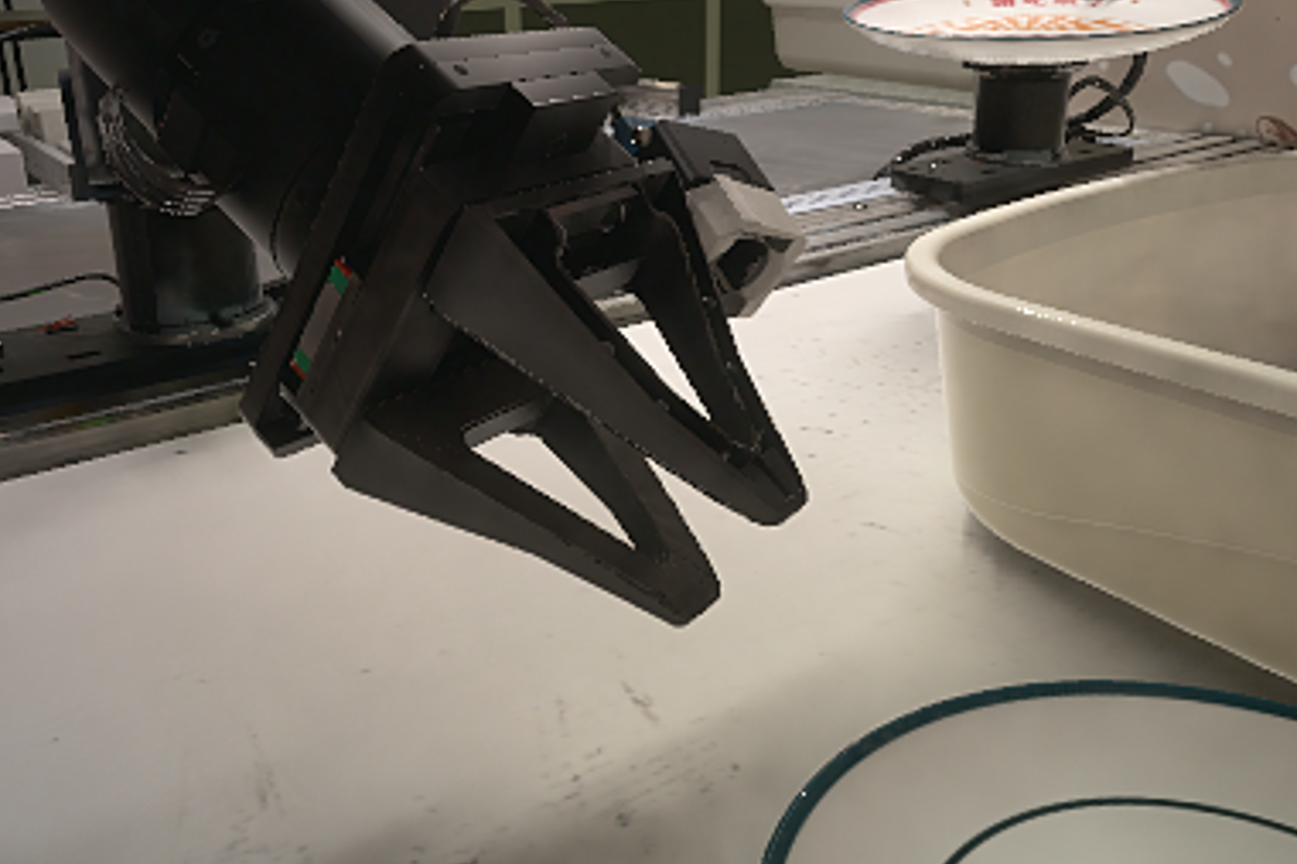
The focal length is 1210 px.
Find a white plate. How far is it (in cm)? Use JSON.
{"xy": [919, 25], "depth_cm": 62.1}
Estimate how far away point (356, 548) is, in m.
0.399
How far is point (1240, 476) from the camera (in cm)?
29.3
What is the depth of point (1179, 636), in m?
0.337
